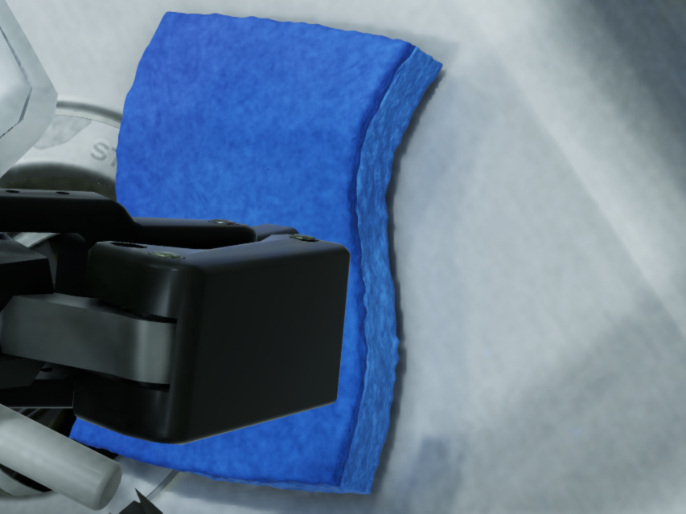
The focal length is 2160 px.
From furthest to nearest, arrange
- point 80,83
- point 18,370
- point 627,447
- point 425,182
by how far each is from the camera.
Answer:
point 80,83
point 425,182
point 627,447
point 18,370

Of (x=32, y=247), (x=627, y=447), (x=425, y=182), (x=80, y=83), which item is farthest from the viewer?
(x=32, y=247)

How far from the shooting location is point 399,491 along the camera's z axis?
0.52m

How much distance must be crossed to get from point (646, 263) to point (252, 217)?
9.5 centimetres

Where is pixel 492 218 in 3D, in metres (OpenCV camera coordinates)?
(0.036, -0.009, 0.524)

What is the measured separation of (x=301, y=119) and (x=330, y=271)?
6.65 inches

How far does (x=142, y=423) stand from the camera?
1.039 feet

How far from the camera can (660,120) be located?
19.94 inches

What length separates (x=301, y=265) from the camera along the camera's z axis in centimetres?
34.5

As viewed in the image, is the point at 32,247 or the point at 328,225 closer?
the point at 328,225

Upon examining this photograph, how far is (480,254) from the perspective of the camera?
0.52 meters

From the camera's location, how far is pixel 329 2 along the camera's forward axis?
21.75 inches

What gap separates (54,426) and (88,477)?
0.35 metres

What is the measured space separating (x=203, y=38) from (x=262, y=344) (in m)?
0.21

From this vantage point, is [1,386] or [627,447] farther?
[627,447]

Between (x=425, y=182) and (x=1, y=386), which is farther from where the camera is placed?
(x=425, y=182)

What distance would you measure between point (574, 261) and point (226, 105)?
93 millimetres

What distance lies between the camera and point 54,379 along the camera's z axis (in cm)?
35.6

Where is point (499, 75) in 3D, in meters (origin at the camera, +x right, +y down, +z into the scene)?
(0.038, -0.044, 0.528)

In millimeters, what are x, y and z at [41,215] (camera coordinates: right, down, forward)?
(-49, -7, 351)

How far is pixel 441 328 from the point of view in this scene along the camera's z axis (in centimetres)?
52.5

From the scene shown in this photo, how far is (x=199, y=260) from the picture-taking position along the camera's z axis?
32.1 centimetres

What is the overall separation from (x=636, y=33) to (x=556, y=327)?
7.2cm
